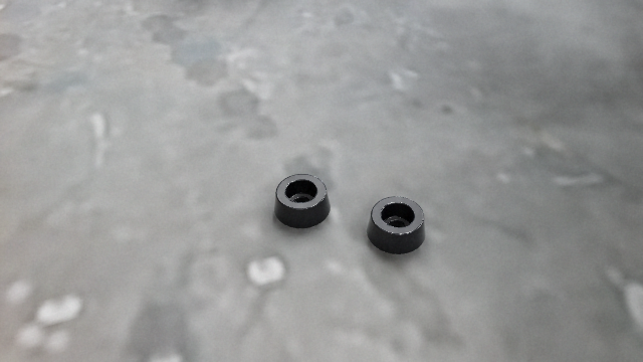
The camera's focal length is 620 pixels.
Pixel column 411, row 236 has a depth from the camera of 157 mm.
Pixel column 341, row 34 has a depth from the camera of 238 mm.
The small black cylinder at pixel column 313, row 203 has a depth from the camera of 164 mm.
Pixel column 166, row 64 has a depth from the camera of 226 mm.
